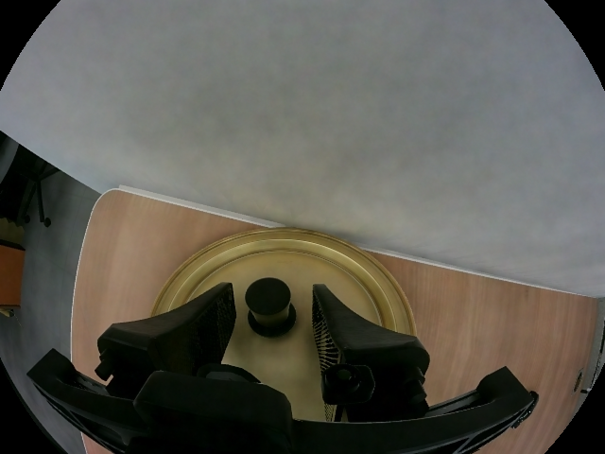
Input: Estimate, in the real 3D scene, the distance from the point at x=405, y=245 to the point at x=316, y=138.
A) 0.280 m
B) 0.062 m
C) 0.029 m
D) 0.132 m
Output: D
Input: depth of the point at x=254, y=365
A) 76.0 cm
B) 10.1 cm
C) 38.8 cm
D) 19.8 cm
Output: B
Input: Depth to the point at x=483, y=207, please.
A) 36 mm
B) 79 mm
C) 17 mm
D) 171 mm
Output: B
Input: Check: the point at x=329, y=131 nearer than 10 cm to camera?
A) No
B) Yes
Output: B
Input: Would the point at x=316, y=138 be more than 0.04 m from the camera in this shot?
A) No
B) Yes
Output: B
